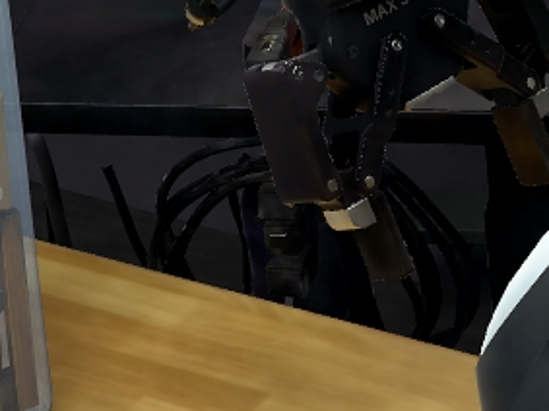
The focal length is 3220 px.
Which one's nearer, the surface at (381,307) or the surface at (127,402)? Tell me briefly. -> That would be the surface at (127,402).
Which one's nearer, the surface at (410,84) or the surface at (214,94)? Tell me briefly. -> That would be the surface at (410,84).
Guess how far the surface at (361,394) is from the lens. Round it. Tell me briefly. -> Close to 148 centimeters.
Q: distance between the surface at (410,84) and the surface at (214,94)? Round it. Tell me briefly. -> It's about 36 centimeters.
Could you estimate how far the surface at (326,208) is from the camera? Round it. Tell me briefly. -> Approximately 132 centimeters.
What's the depth to the surface at (185,400)? Round it. Tell me briefly. -> I'd say 149 centimeters.
In the actual world, the surface at (185,400) is how far from the surface at (326,208)? Round it. Tell me briefly. -> It's about 21 centimeters.
